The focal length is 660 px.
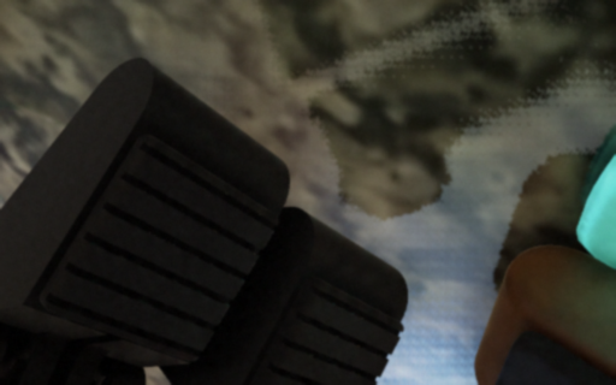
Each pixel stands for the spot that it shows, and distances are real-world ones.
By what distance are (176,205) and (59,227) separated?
12 millimetres

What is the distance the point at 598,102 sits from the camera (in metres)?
0.08

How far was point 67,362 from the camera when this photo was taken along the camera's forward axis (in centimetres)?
7.7

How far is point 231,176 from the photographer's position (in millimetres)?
75

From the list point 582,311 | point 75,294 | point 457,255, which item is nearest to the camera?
point 75,294

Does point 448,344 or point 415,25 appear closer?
point 415,25

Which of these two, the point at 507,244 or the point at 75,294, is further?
the point at 507,244

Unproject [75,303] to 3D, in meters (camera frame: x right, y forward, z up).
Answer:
(-0.023, 0.065, -0.011)

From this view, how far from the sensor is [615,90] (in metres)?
0.08

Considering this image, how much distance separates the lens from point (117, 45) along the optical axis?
101 millimetres

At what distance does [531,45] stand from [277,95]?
0.04 m

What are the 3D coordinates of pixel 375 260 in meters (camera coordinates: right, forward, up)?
(0.010, 0.096, -0.010)

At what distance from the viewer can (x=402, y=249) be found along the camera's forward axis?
10.9 centimetres

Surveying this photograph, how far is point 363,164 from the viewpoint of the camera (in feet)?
0.33

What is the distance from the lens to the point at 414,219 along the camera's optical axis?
10.4 centimetres

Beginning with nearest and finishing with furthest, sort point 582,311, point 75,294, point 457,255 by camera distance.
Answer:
point 75,294, point 582,311, point 457,255

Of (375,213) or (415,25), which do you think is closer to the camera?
(415,25)

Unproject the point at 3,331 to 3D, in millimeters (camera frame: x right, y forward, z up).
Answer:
(-33, 71, -15)

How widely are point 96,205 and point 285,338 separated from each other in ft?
0.10

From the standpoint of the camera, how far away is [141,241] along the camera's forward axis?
68mm

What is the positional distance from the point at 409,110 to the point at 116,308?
0.152ft
